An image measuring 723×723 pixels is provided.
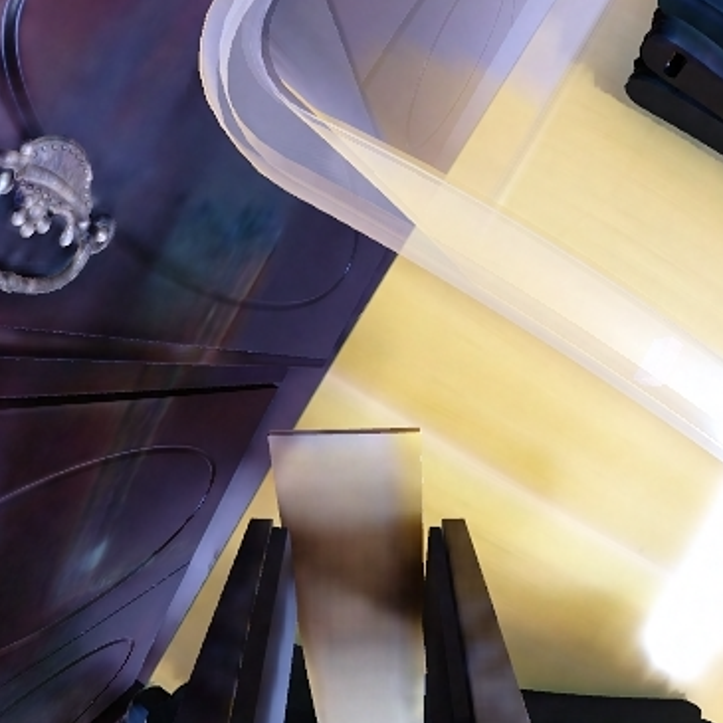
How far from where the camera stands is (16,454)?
26.3 cm

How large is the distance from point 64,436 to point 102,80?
0.763 ft

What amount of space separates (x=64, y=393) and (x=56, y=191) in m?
0.179

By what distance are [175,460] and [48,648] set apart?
0.234 metres

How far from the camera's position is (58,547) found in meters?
0.350

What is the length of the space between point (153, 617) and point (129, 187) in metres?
0.682

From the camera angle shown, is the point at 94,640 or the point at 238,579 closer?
the point at 238,579

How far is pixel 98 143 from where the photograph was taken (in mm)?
168

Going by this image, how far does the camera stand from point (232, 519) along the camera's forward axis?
745 millimetres

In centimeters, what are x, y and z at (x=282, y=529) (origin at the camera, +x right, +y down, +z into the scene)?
(-1.4, 3.0, 9.0)

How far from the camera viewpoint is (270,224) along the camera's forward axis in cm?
34.0

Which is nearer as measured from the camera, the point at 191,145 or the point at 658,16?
the point at 658,16

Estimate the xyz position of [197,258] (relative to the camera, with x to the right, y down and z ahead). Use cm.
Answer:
(-9.0, -5.6, 27.9)

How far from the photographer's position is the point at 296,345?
535mm

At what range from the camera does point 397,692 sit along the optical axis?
9.7 cm

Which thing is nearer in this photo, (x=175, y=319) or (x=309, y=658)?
(x=309, y=658)

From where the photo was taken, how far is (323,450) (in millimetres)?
95
